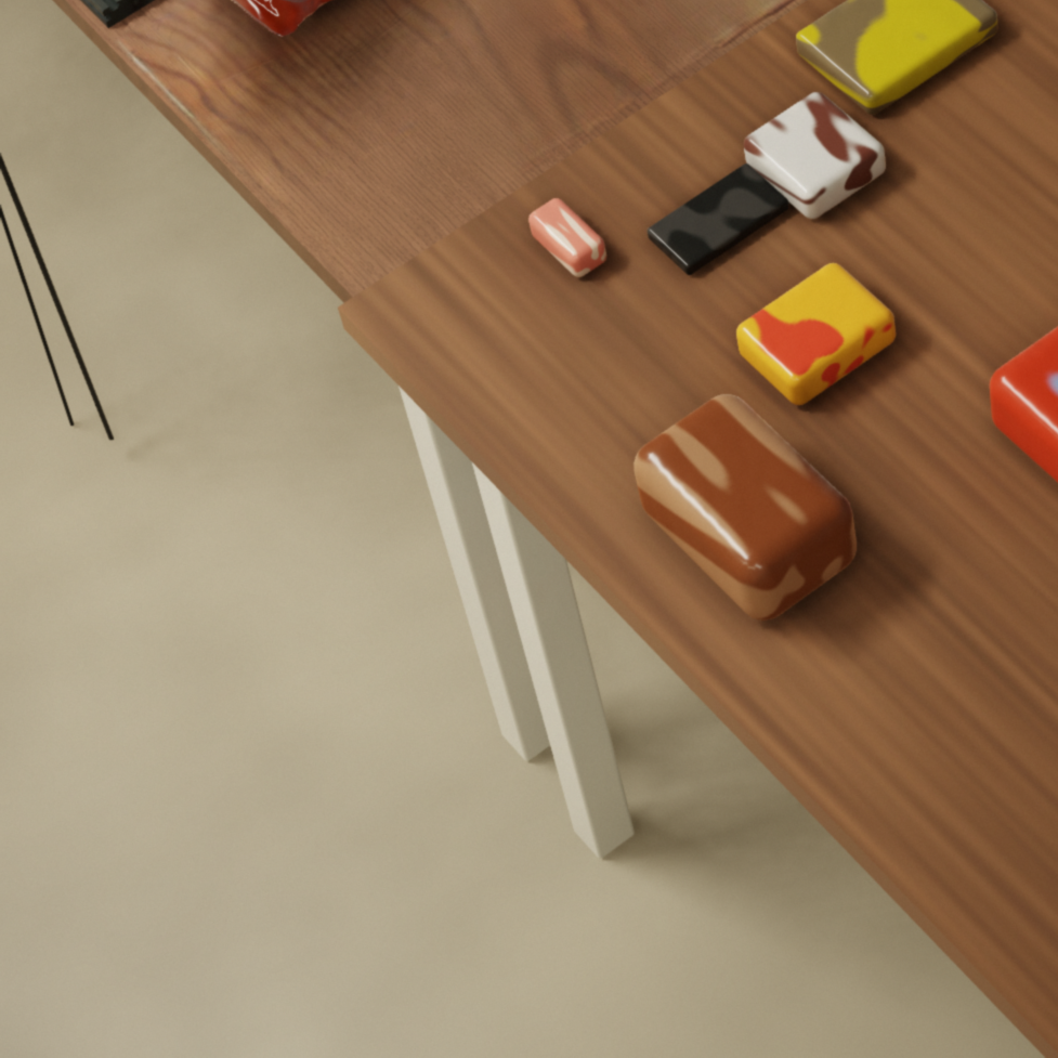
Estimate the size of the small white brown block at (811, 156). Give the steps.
Real size ≈ 7.7 cm
Opposite edges: (771, 184), (859, 124)
Size in pixels = √((859 − 771)² + (184 − 124)²) = 107 px
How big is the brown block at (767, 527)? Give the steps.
Real size ≈ 14.5 cm
Opposite edges: (669, 428), (823, 583)
Size in pixels = √((823 − 669)² + (583 − 428)²) = 218 px
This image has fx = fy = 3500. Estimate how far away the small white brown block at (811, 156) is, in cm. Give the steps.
Depth = focal length × real size ÷ size in pixels = 3500 × 7.7 ÷ 107 = 251.9 cm
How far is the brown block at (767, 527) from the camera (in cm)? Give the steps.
Depth = focal length × real size ÷ size in pixels = 3500 × 14.5 ÷ 218 = 232.8 cm
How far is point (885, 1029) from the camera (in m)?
2.923
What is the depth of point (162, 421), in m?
3.408
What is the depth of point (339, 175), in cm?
257.9
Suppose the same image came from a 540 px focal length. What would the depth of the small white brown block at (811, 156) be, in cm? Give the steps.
Depth = focal length × real size ÷ size in pixels = 540 × 7.7 ÷ 107 = 38.9 cm
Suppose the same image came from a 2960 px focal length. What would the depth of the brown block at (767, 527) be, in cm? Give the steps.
Depth = focal length × real size ÷ size in pixels = 2960 × 14.5 ÷ 218 = 196.9 cm
